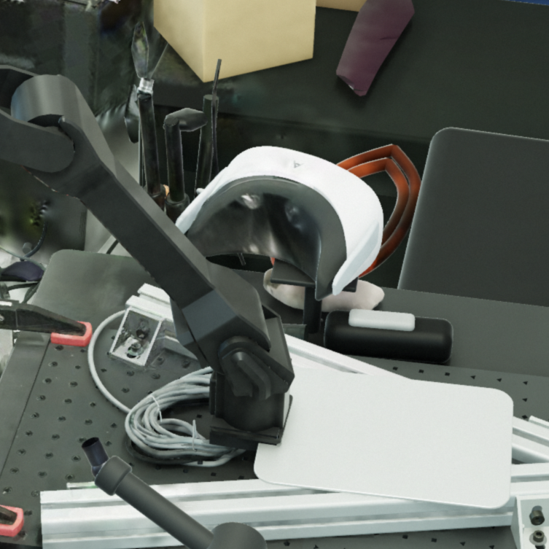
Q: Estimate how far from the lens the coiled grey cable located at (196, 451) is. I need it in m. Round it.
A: roughly 1.7m
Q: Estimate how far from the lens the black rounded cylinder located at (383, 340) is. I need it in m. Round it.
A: roughly 1.8m
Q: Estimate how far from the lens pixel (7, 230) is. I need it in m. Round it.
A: roughly 3.1m
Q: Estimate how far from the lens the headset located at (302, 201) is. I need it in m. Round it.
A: roughly 1.8m
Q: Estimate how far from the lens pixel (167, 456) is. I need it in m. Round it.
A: roughly 1.7m
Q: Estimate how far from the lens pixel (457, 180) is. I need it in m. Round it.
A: roughly 2.5m
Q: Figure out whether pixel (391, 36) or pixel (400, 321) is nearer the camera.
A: pixel (400, 321)
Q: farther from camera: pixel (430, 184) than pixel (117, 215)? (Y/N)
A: Y
